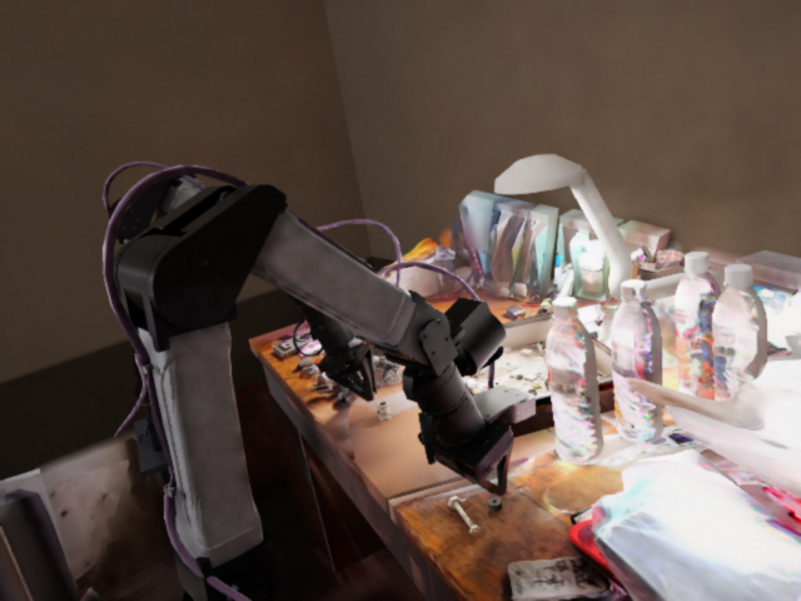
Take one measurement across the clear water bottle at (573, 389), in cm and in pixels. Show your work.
True span ≈ 6.0 cm
Opposite edges: (550, 392), (598, 387)
Span in pixels = √((598 - 550)² + (392 - 387)²) = 48 px
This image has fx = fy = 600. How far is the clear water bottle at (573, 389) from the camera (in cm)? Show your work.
Distance from the camera = focal length × true span / span in pixels = 600 × 6.0 / 48 = 75.0 cm
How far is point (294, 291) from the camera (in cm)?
51.4
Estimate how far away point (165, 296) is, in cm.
41.0
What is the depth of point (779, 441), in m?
0.698
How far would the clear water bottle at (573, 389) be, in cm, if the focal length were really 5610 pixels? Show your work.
Distance from the camera = focal length × true span / span in pixels = 5610 × 6.0 / 48 = 701.2 cm
